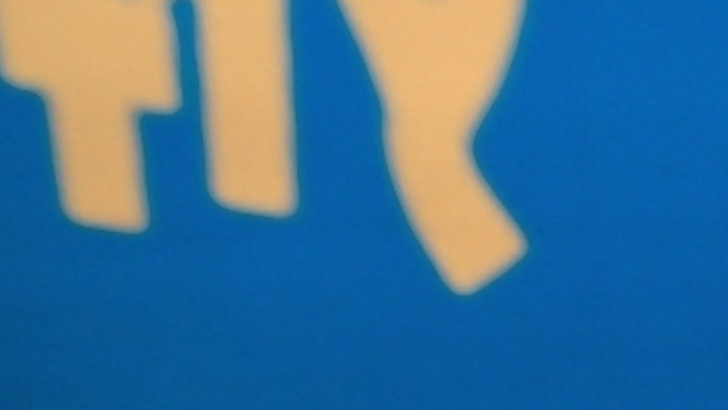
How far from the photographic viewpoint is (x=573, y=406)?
0.09m

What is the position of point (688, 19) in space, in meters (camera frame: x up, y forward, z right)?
(0.008, 0.073, 0.013)

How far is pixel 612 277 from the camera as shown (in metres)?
0.08

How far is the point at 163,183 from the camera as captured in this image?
8.0cm

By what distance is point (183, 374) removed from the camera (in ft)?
0.29

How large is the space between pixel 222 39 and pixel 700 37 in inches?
0.78

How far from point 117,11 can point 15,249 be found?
14 millimetres

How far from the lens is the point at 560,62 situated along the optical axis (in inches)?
2.93

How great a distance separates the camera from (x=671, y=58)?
0.07 meters

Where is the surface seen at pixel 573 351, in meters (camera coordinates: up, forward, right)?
(-0.007, 0.084, 0.010)

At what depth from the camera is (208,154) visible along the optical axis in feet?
0.26

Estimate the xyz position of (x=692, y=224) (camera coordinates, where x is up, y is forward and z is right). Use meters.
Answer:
(-0.001, 0.079, 0.015)

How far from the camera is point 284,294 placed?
0.274 feet

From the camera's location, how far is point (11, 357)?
0.09 metres
